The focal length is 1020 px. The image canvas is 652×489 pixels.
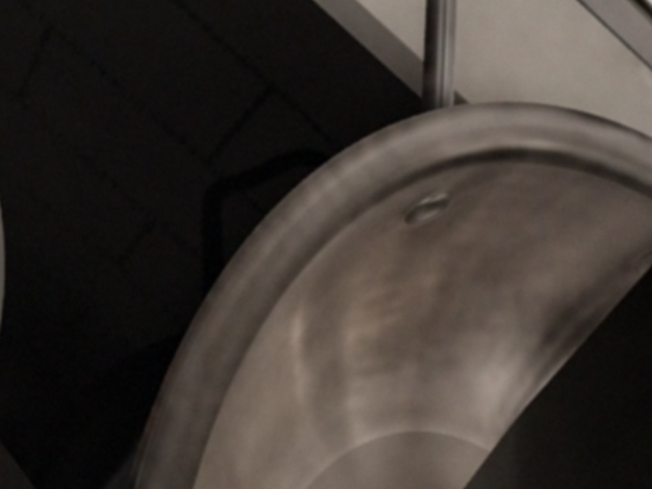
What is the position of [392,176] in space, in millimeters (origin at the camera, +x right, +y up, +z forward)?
(5, 6, 84)

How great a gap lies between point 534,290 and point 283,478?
36 mm

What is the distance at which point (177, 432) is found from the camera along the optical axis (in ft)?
0.218

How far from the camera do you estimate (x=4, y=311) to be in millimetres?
99

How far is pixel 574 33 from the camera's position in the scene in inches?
6.39

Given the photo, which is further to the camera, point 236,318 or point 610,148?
point 610,148

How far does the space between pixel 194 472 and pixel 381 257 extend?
0.039 meters

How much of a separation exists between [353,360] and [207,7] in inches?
1.90

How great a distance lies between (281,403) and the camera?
100 mm

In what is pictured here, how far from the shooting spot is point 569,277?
0.115 meters

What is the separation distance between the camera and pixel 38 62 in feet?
0.364

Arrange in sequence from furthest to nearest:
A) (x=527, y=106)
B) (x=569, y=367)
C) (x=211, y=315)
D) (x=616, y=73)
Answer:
(x=616, y=73), (x=527, y=106), (x=211, y=315), (x=569, y=367)

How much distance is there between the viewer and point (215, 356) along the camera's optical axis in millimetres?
70

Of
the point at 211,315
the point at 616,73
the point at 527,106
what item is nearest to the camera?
the point at 211,315

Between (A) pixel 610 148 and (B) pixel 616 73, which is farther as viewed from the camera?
(B) pixel 616 73

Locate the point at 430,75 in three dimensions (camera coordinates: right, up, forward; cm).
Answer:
(1.0, 1.6, 9.6)

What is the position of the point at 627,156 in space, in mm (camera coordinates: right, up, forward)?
(29, 9, 102)

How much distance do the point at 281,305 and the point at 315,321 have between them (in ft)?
0.034

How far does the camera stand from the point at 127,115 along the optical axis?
114 millimetres

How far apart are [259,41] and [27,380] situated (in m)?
0.053

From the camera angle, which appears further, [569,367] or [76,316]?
[76,316]

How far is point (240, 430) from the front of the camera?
0.313ft

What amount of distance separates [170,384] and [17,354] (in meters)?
0.037
